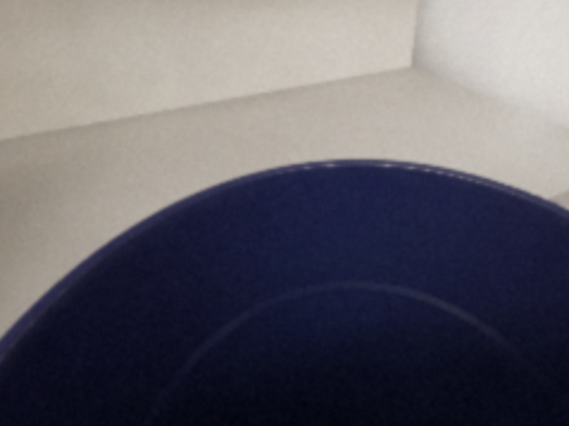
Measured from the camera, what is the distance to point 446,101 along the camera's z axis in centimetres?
36.4

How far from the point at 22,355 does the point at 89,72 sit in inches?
14.65

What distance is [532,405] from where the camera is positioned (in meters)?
0.064

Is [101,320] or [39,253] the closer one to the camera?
[101,320]

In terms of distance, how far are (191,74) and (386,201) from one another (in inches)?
14.34

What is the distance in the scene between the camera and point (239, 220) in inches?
2.60

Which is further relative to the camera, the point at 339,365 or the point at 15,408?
the point at 339,365

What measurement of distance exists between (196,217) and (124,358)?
23 mm

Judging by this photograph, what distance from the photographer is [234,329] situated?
7.7cm

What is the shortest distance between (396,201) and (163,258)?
41 millimetres

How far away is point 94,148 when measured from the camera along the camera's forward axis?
1.087 feet

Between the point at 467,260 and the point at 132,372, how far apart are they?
0.197 ft

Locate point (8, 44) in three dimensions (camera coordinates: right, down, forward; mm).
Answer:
(-223, -142, 323)

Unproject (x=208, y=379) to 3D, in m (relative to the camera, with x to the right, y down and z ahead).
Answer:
(-0.014, 0.033, 0.077)

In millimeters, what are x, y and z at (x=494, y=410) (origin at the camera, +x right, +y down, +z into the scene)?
(45, 41, 74)

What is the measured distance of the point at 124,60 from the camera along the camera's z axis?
35.6 centimetres

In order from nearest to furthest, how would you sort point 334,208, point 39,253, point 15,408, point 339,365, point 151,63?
point 15,408 → point 334,208 → point 339,365 → point 39,253 → point 151,63

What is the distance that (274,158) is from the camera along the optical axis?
29.3 centimetres

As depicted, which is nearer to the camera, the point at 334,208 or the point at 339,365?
the point at 334,208

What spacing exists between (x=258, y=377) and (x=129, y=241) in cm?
5.2

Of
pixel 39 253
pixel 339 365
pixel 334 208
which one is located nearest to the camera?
pixel 334 208

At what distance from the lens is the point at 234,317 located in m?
0.077

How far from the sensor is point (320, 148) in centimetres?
30.0
